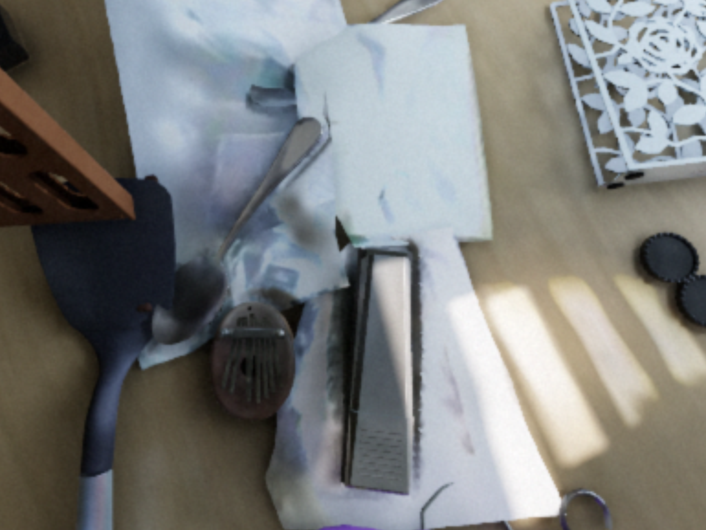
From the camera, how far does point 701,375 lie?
295 millimetres

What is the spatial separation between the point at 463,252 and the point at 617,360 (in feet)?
0.369

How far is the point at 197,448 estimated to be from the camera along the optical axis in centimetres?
28.6

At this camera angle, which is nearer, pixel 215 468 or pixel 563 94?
pixel 215 468

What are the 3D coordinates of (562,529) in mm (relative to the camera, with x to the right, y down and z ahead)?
(117, 147, 285)

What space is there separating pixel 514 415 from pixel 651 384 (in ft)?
0.290

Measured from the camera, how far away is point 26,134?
0.168 meters

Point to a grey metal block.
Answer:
(387, 413)

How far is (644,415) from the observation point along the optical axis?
0.957 feet

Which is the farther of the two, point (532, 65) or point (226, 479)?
point (532, 65)

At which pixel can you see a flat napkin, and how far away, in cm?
(419, 90), 29.8 cm

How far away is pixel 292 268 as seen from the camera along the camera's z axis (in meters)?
0.284

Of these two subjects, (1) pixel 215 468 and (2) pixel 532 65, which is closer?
(1) pixel 215 468

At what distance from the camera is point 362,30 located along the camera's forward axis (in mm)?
296

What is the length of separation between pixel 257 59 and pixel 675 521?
0.390 m

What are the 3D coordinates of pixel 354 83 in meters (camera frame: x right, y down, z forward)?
(-0.001, -0.137, 0.296)

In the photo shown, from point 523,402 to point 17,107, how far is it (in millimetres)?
315

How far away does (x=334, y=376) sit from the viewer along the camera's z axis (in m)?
0.282

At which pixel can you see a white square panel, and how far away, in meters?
(635, 98), 0.277 meters

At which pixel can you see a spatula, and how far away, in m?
[92, 276], 0.269 m

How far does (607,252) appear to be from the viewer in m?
0.302
